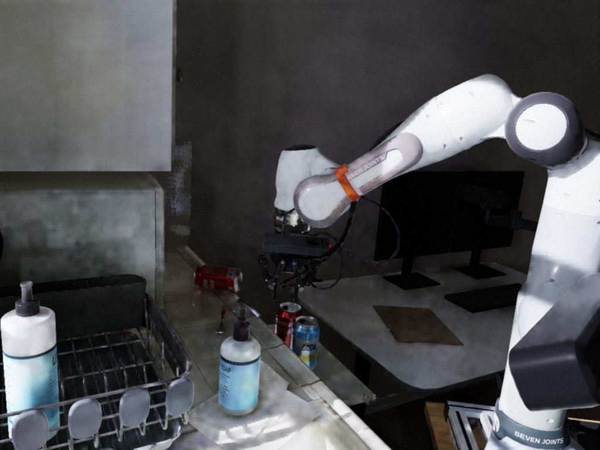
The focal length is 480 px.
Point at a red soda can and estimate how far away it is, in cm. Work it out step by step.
Pixel: (220, 276)
Edges: (194, 275), (241, 281)
Apparent size = sqrt((241 - 194)^2 + (281 - 275)^2) = 47 px
Real size: about 13.1 cm
Distance = focal length * real size / apparent size = 480 * 13.1 / 47 = 133.8 cm
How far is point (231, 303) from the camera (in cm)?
125.8
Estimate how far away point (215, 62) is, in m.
1.595
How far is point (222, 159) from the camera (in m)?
1.690
